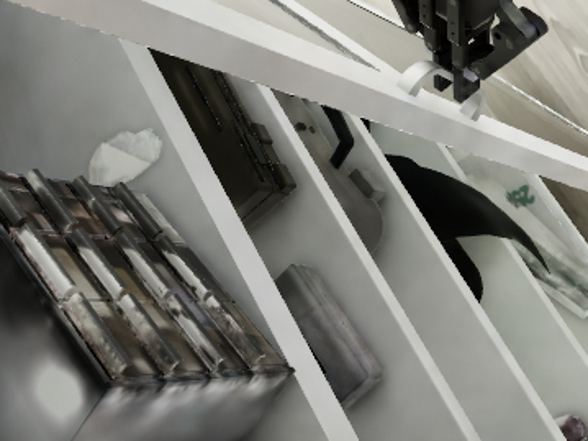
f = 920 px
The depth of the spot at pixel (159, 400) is 0.59 m.
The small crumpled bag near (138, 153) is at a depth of 0.81 m.
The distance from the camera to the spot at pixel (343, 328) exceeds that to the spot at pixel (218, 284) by 0.21 m.
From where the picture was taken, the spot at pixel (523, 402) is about 1.05 m away.
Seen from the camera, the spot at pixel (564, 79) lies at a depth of 1.78 m.
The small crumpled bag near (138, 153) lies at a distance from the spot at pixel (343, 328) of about 0.29 m.
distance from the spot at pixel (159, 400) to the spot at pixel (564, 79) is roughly 1.39 m
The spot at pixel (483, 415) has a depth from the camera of 1.08 m.
